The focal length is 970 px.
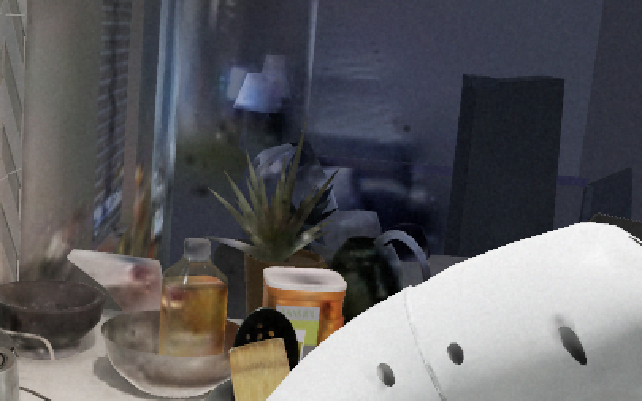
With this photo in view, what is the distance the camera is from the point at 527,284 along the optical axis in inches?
17.07

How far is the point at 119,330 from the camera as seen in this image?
168.1 centimetres

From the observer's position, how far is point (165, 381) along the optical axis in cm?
153.3

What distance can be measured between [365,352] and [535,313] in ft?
0.26

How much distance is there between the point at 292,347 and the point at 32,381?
2.635 feet

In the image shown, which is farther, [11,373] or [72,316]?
[72,316]

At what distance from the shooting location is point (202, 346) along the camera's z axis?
1.60 m

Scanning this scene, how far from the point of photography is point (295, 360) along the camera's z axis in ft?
3.13

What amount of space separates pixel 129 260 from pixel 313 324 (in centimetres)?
56.0

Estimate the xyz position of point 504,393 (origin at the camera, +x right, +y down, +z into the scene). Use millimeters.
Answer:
(79, 84, 422)

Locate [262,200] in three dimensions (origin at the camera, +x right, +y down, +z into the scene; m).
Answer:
(-0.114, 0.000, 1.871)

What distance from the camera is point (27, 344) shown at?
168.0cm

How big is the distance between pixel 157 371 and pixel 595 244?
3.868 feet

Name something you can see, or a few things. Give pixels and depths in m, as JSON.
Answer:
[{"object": "potted plant", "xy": [284, 244], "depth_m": 1.903}, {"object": "oil bottle", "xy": [203, 314], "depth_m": 1.593}]

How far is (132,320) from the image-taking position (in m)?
1.71

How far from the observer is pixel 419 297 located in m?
0.46
